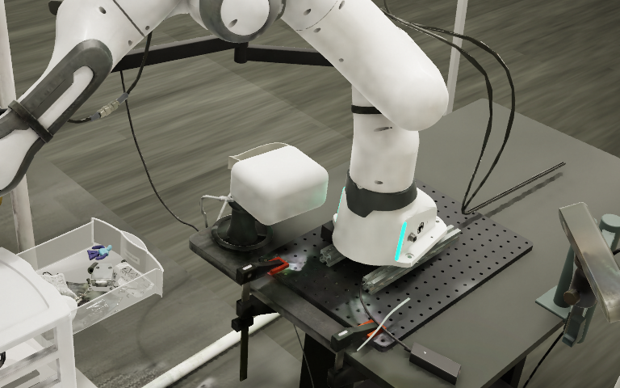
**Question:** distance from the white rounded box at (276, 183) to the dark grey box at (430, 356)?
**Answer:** Roughly 0.40 meters in a straight line.

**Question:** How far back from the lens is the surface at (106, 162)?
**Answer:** I'd say 3.26 meters.

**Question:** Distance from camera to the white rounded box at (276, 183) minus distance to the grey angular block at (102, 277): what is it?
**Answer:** It's 0.30 meters farther away.

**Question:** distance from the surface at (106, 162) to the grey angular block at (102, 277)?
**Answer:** Roughly 2.03 meters.

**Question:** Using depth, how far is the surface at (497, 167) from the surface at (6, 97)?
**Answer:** My estimate is 1.04 meters.

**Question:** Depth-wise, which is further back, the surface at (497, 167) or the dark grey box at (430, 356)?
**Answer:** It would be the surface at (497, 167).

